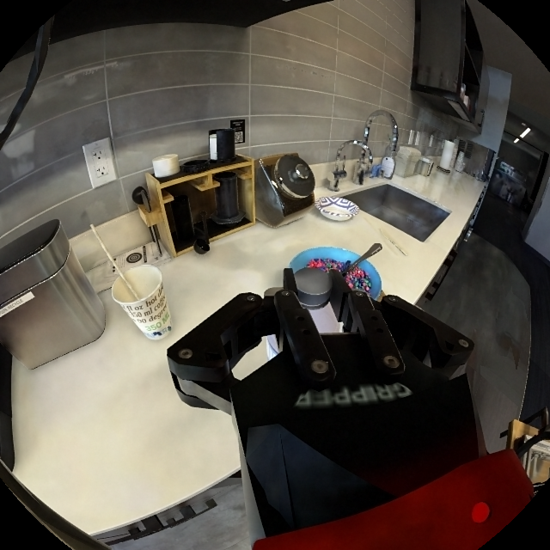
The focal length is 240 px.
Looking at the paper cup at [149, 276] and the black lid at [204, 165], the one further back is the black lid.
Judging by eye, point [324, 129] is 80.6 cm from the camera.
As the crow flies, point [357, 89] to the steel bin at [39, 269] is 121.5 cm.
